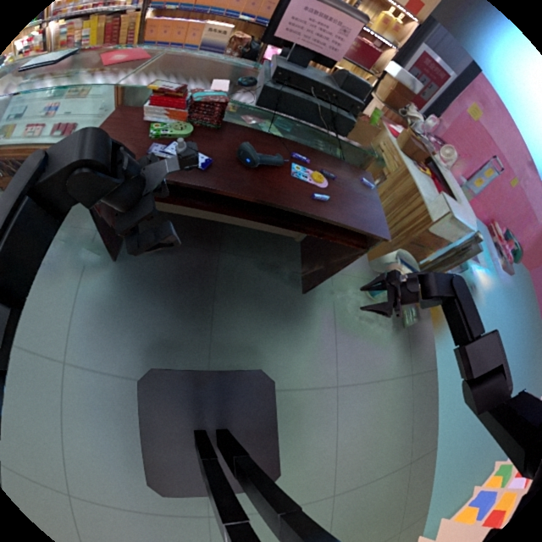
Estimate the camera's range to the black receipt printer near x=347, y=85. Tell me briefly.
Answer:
72.7 cm from the camera.
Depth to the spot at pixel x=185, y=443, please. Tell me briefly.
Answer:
About 76.2 cm from the camera.
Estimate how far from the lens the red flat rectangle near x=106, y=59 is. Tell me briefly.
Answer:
About 65.5 cm.
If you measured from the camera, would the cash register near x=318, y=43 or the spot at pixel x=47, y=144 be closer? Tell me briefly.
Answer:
Looks like the cash register near x=318, y=43.
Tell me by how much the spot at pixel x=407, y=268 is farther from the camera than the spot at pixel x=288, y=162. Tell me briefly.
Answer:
The gap is 61.9 cm.
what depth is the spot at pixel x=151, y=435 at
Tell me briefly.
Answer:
Around 72.3 cm.
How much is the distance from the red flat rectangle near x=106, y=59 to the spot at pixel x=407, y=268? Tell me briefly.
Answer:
Best guess: 222.4 cm.
